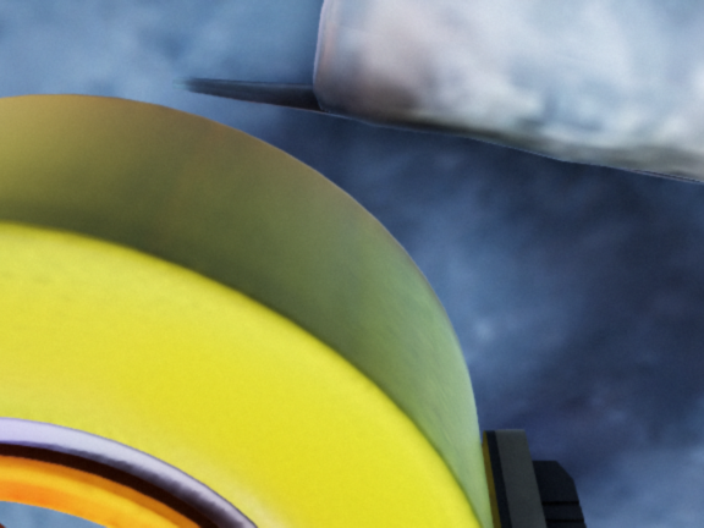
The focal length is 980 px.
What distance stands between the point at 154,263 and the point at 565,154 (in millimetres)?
142

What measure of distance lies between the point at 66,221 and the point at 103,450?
0.094 feet

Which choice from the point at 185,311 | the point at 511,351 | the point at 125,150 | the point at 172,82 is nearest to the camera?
the point at 185,311

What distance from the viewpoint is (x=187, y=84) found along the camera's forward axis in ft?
0.756

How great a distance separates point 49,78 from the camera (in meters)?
0.233

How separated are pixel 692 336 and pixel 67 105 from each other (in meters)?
0.187

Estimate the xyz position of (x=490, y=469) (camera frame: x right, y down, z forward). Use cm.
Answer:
(2.2, 3.3, 15.5)

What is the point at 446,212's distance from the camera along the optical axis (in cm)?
25.0

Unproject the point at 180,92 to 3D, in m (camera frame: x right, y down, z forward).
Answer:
(-0.040, -0.040, 0.233)

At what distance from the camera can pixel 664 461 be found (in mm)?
288

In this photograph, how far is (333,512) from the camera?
0.124 meters

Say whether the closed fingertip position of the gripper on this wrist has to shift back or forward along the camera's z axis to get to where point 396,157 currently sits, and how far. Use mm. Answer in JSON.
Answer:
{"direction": "forward", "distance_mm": 77}

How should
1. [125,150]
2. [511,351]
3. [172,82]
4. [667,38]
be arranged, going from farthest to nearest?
[511,351]
[172,82]
[667,38]
[125,150]

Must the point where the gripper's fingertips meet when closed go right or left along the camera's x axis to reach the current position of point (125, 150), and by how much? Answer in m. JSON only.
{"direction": "left", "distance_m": 0.035}

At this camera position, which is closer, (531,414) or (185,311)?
(185,311)

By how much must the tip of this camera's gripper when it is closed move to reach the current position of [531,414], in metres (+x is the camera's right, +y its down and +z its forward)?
(0.047, 0.005, 0.117)

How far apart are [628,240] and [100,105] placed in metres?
0.155

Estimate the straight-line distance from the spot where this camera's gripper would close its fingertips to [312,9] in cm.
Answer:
11.5

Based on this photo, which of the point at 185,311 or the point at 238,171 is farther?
the point at 238,171

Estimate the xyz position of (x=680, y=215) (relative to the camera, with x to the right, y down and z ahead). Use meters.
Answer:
(0.085, -0.013, 0.252)

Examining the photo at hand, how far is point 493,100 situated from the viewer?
0.721 feet

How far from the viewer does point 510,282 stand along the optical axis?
0.259m

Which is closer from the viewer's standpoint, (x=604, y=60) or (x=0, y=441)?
(x=0, y=441)

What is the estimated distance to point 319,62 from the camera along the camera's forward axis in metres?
0.224

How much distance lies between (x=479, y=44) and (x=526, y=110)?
0.019 metres

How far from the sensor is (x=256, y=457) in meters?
0.120

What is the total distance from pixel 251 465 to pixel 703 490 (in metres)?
0.212
